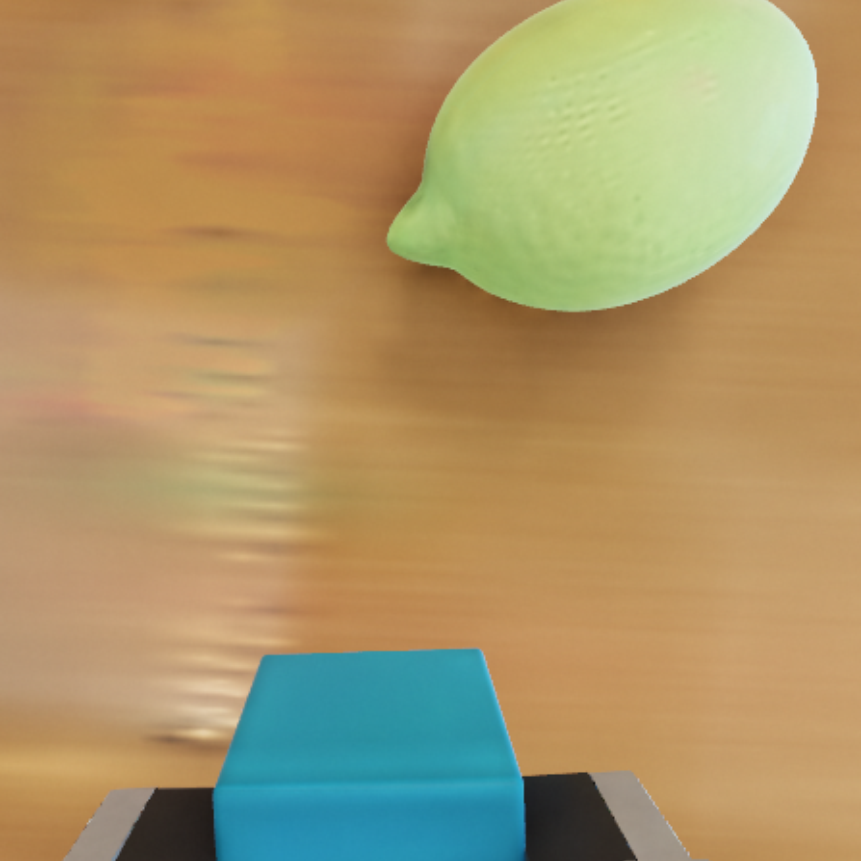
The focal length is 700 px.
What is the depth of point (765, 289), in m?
0.133
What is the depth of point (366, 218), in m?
0.132
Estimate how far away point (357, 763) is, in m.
0.067
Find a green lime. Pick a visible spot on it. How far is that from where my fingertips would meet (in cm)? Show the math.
Where the fingertips would meet: pixel (374, 834), depth ≈ 8.1 cm
Green lime: pixel (653, 189), depth ≈ 8.8 cm
Ahead = object depth − fingertip depth = 8.8 − 8.1 = 0.7 cm
Right of the fingertips ≈ 3.5 cm
Down from the fingertips ≈ -7.6 cm
Distance = √(ahead² + right² + down²) = √(0.7² + 3.5² + (-7.6)²) = 8.4 cm
